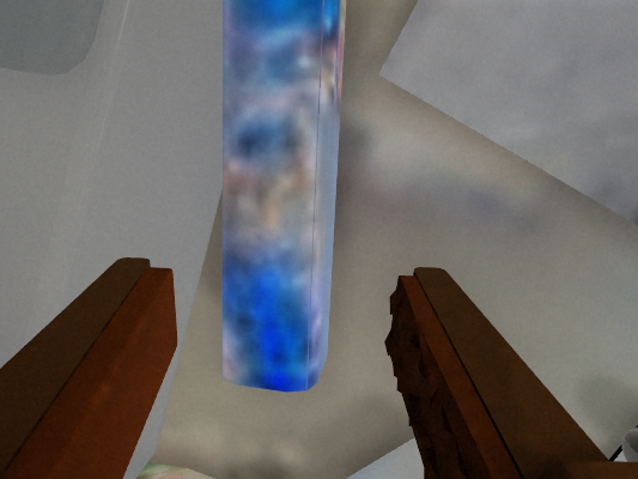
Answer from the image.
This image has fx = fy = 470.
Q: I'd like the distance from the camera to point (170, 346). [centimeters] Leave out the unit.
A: 6.1
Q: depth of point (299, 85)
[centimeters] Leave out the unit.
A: 7.8
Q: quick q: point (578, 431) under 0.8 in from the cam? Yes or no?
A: No
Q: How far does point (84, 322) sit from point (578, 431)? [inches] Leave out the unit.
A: 1.8
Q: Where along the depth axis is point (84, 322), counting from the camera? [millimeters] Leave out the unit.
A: 46
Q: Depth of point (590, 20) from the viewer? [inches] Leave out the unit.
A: 3.4
